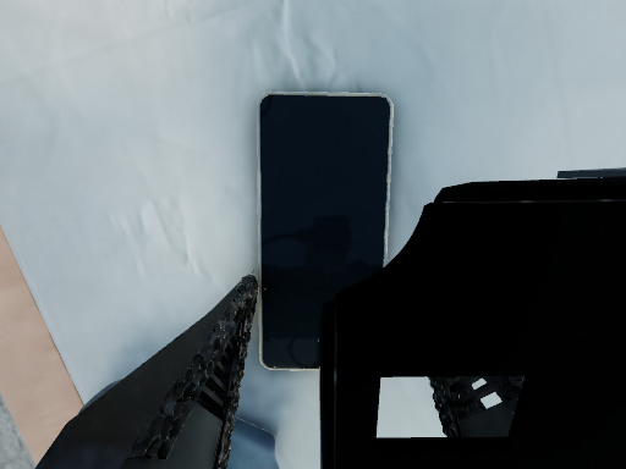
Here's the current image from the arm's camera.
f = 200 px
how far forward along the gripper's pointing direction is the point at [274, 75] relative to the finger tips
Roughly 8.1 cm
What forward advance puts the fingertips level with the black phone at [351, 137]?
Roughly 4.9 cm
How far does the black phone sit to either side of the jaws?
Right by 1.1 cm
